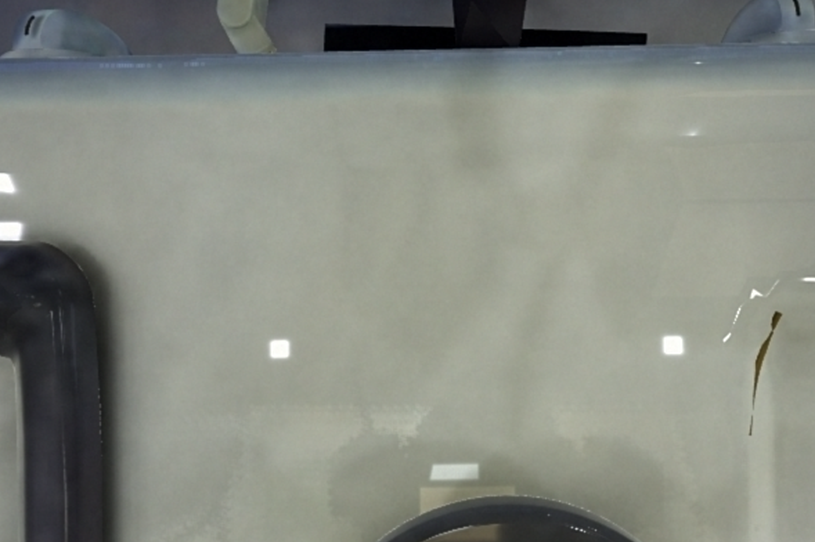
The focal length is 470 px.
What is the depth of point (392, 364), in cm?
11.7
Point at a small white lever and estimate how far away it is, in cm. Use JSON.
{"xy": [248, 21], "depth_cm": 21.4}
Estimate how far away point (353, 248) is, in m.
0.12
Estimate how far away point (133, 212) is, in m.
0.12
